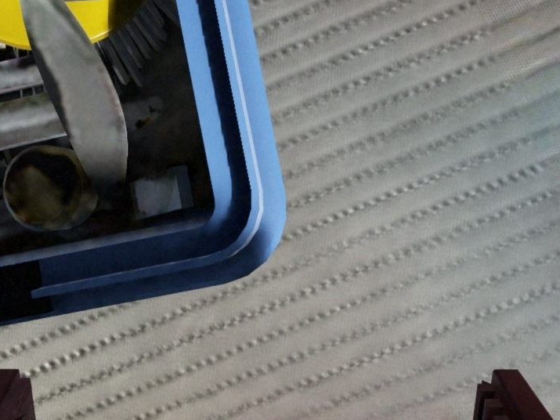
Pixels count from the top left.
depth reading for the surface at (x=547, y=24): 29.6 cm
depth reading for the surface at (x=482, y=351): 29.6 cm
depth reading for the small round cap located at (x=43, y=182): 22.6 cm
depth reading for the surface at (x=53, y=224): 22.8 cm
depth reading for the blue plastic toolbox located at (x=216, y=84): 18.1 cm
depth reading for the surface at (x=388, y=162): 29.8 cm
